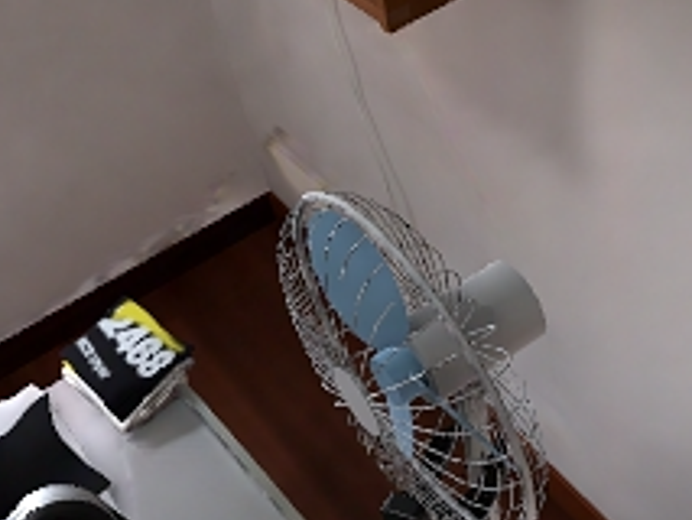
closest to cam between point (505, 313) and point (157, 498)?
A: point (505, 313) B: point (157, 498)
=> A
Find the depth of point (313, 375).
A: 2.51 m B: 1.14 m C: 1.69 m
=> A
In this picture, how far from the camera is point (108, 284)?
A: 1.27 m B: 2.71 m C: 5.80 m
=> B
What distance is there between point (229, 294) and point (505, 313)?
A: 1.71 m B: 1.08 m
=> A
Say whether point (229, 294) is located less than 5 m from the camera that shot this.
A: Yes B: No
=> A
depth of point (141, 485)
A: 1.49 m B: 5.11 m C: 2.76 m D: 0.80 m
=> A
